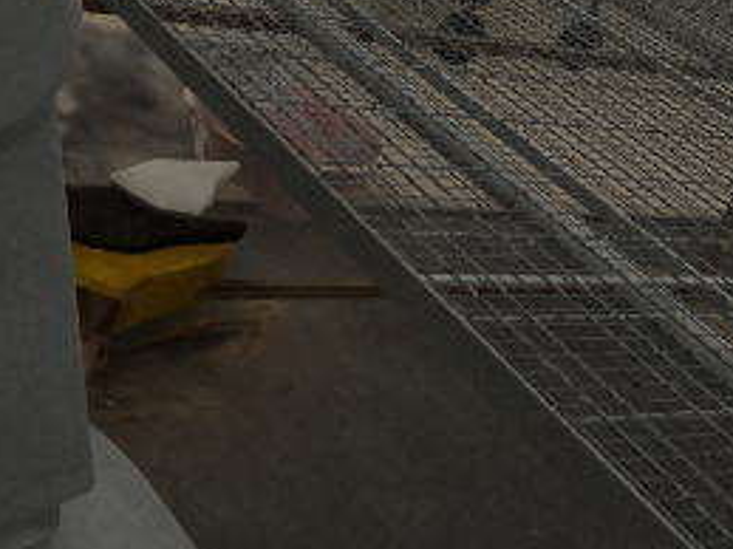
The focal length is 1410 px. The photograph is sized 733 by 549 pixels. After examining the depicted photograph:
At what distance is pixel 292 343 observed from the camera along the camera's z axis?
2203mm

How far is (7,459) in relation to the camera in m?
1.050

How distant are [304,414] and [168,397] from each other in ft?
0.673

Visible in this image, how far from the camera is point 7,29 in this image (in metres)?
0.809

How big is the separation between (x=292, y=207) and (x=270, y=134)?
1305mm

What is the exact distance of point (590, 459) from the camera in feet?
3.159

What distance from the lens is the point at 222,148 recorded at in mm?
2527

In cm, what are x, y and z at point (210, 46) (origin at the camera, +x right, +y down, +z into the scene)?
(-16.9, -24.7, 151.4)

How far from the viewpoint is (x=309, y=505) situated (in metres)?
1.852

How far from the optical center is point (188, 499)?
177.3cm

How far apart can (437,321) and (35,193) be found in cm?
33.0

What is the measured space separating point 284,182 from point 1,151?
39.9 cm

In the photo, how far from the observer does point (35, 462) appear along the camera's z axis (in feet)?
3.509

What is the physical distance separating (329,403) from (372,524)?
271 mm

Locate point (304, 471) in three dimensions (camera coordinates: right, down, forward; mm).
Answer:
(-85, 266, 1914)

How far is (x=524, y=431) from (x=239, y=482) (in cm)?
88.9

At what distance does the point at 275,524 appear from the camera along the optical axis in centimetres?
179.0

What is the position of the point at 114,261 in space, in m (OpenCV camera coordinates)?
(-0.357, -0.018, 1.978)
